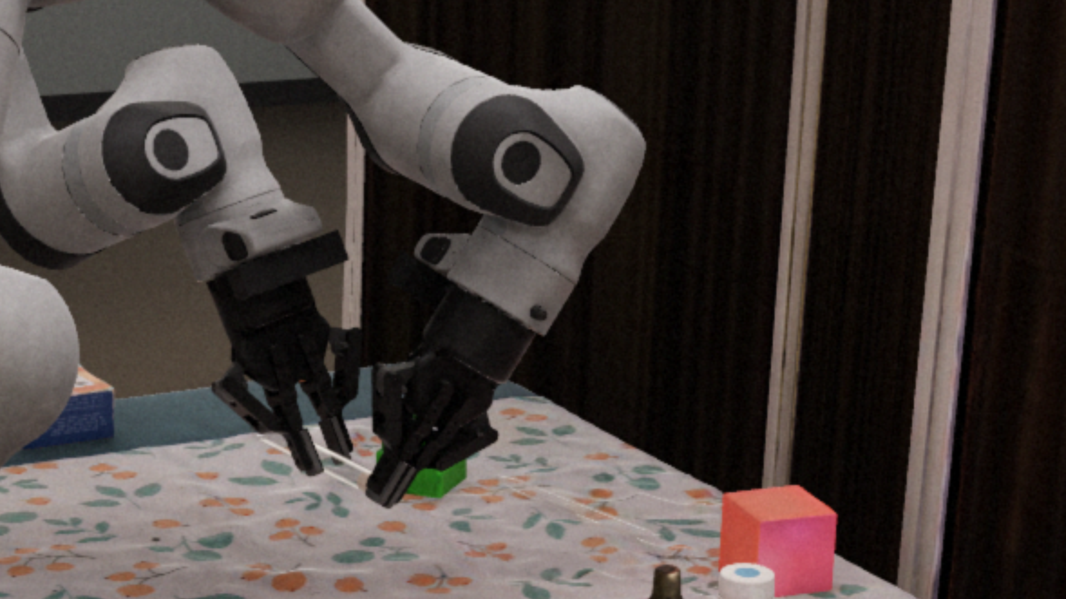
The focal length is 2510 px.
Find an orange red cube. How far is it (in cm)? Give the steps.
Pixel: (755, 534)
Edges: (720, 537), (833, 543)
Apparent span = √((833 - 720)² + (543 - 537)²) = 113 px
Actual span ≈ 9.7 cm
Distance = focal length × actual span / apparent span = 2510 × 9.7 / 113 = 215.5 cm
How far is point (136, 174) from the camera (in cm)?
186.3
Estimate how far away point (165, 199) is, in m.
1.880
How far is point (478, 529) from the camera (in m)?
2.183
